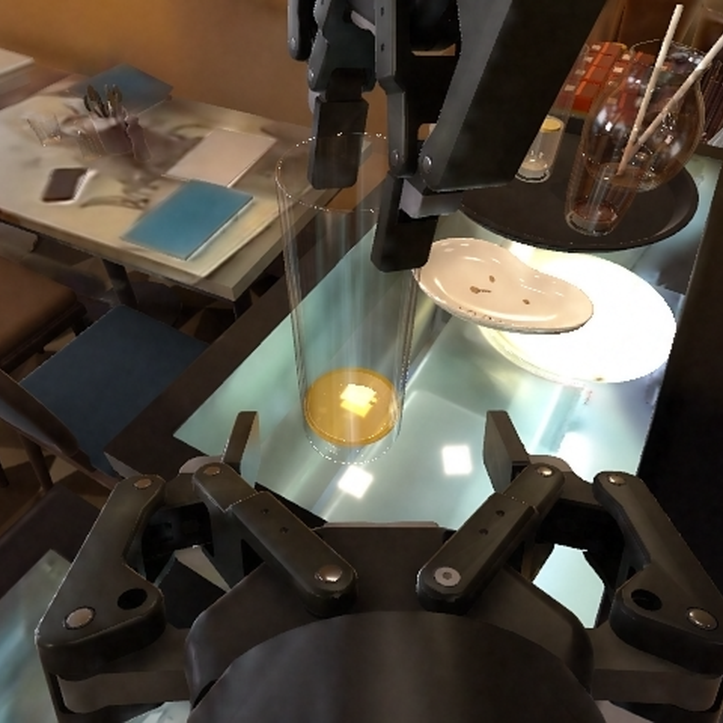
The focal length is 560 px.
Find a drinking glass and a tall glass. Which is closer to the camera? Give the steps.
Drinking glass: at (622, 164), depth ~ 69.2 cm
Tall glass: at (353, 335), depth ~ 23.8 cm
Compare the depths: 23.8 < 69.2
Closer: tall glass
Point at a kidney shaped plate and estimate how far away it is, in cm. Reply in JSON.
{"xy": [561, 305], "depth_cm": 59.8}
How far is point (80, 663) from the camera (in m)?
0.110
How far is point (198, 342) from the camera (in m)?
1.596
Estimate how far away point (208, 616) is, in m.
0.118
